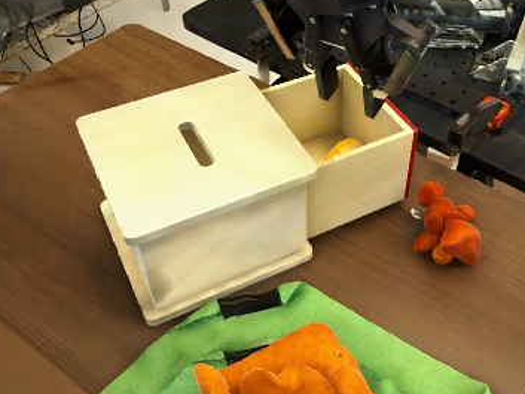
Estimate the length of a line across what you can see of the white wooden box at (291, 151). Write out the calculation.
Actual span ≈ 28.2 cm
Edge pixels: (107, 226), (397, 109)
Apparent span = sqrt((397 - 107)^2 + (226 - 109)^2) = 313 px
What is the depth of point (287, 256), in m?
0.560
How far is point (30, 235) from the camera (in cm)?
58.1
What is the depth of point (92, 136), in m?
0.517
